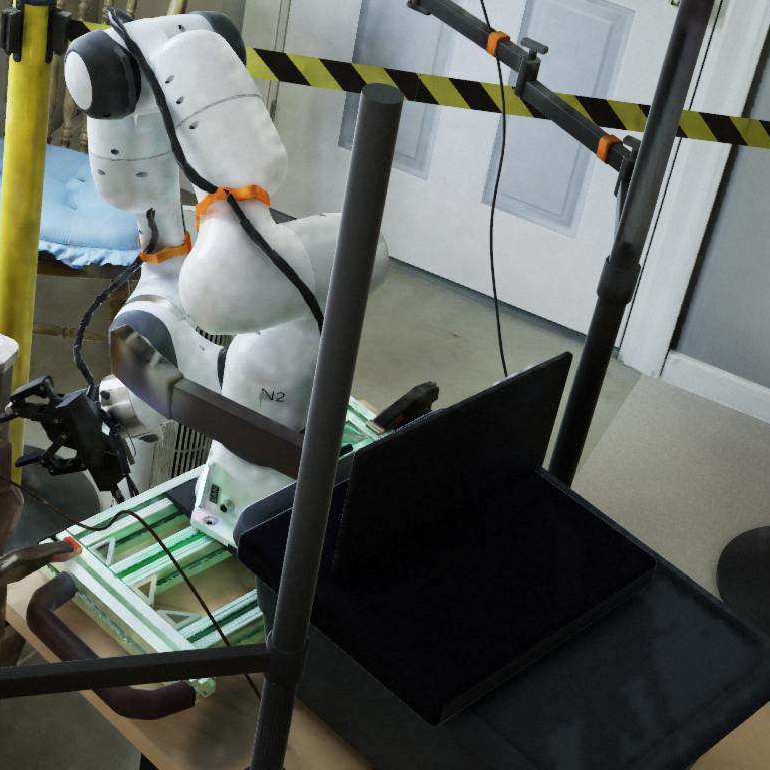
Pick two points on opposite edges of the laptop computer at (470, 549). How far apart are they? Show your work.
Real size ≈ 26.9 cm
Edges: (409, 425), (528, 664)
Size in pixels = √((528 − 409)² + (664 − 425)²) = 267 px
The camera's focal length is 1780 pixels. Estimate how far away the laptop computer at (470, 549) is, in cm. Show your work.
Distance = focal length × real size / size in pixels = 1780 × 26.9 / 267 = 179.3 cm
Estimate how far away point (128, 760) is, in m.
2.783
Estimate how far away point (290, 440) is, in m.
1.606
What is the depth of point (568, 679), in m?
1.811
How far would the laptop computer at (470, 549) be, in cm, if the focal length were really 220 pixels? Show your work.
Distance = focal length × real size / size in pixels = 220 × 26.9 / 267 = 22.2 cm
